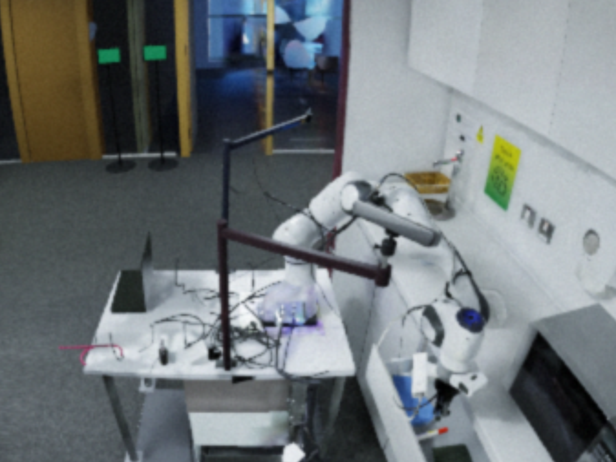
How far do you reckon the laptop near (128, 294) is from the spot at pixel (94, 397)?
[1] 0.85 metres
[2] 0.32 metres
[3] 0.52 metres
[1] 0.85 metres

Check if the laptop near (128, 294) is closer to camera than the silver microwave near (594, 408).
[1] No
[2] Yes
[1] No

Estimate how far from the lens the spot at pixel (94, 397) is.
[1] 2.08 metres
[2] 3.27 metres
[1] 2.08 metres

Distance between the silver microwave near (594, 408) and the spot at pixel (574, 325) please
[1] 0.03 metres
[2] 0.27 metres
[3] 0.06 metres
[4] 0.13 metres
[2] 0.27 metres

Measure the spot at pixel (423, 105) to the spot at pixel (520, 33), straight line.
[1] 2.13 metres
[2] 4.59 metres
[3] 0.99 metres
[3] 0.99 metres

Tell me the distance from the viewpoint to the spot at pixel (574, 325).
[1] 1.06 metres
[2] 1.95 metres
[1] 1.06 metres

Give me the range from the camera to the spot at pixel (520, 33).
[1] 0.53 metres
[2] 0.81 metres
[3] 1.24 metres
[3] 1.24 metres

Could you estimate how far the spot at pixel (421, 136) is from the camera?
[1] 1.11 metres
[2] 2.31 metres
[2] 2.31 metres

